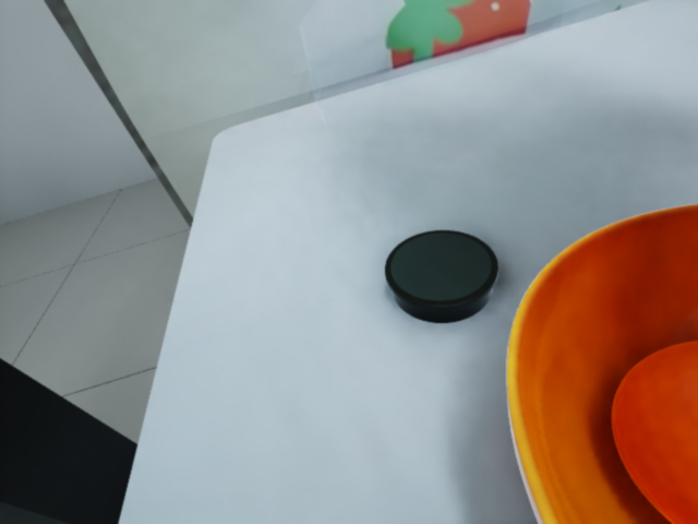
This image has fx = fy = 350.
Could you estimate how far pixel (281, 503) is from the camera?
About 10.5 cm
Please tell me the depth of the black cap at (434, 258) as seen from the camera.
About 15.0 cm
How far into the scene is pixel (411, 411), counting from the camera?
About 11.7 cm
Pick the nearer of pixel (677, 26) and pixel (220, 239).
Pixel (220, 239)
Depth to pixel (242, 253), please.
About 20.4 cm
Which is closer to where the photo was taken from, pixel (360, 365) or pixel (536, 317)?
Pixel (536, 317)
